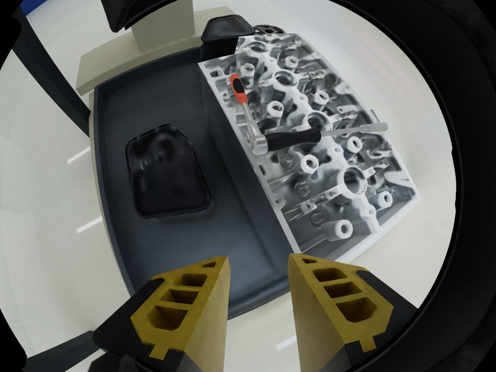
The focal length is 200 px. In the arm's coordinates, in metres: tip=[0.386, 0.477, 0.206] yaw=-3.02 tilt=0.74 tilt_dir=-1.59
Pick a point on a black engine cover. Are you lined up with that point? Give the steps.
Black engine cover: at (162, 156)
Where the gripper would land if it went straight down: (237, 252)
Gap right in the picture ≈ -0.129 m
Gap up in the picture ≈ 0.157 m
Picture right, in the arm's axes = (cos(yaw), sin(yaw)) = (cos(-3.02), sin(-3.02)) = (-0.993, -0.121)
Picture up, in the arm's axes = (-sin(yaw), cos(yaw)) = (0.121, -0.993)
Move = gap right × picture right + gap up × picture up = -0.129 × (-0.993, -0.121) + 0.157 × (0.121, -0.993) = (0.147, -0.140) m
Goal = tip + move = (0.386, 0.477) + (0.147, -0.140) = (0.533, 0.337) m
Distance to move = √(0.147² + (-0.140)²) = 0.203 m
Lined up (within 0.02 m)? 0.203 ≥ 0.02, so no
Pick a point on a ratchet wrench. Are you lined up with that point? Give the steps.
Ratchet wrench: at (262, 143)
Where the gripper would land if it went straight down: (237, 252)
Gap right in the picture ≈ 0.020 m
Gap up in the picture ≈ 0.112 m
Picture right, in the arm's axes = (cos(yaw), sin(yaw)) = (cos(-3.02), sin(-3.02)) = (-0.993, -0.121)
Picture up, in the arm's axes = (-sin(yaw), cos(yaw)) = (0.121, -0.993)
Move = gap right × picture right + gap up × picture up = 0.020 × (-0.993, -0.121) + 0.112 × (0.121, -0.993) = (-0.006, -0.114) m
Goal = tip + move = (0.386, 0.477) + (-0.006, -0.114) = (0.380, 0.363) m
Distance to move = √((-0.006)² + (-0.114)²) = 0.114 m
Lined up (within 0.02 m)? 0.114 ≥ 0.02, so no
